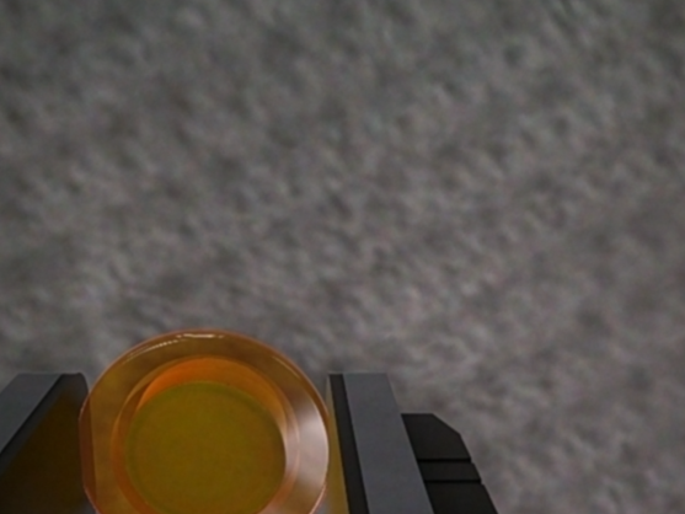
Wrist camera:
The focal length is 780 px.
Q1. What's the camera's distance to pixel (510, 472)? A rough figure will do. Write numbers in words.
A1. Four inches.

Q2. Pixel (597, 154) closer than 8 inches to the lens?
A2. Yep.

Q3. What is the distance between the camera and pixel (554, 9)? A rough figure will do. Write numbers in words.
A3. Four inches.

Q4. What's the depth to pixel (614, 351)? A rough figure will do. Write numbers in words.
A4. Four inches.

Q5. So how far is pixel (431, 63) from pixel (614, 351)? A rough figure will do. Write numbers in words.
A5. Two inches.

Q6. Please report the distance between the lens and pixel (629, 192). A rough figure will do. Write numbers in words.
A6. Four inches.

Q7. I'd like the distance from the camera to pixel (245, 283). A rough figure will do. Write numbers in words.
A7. Four inches.

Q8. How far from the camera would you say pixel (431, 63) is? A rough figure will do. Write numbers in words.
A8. Four inches.

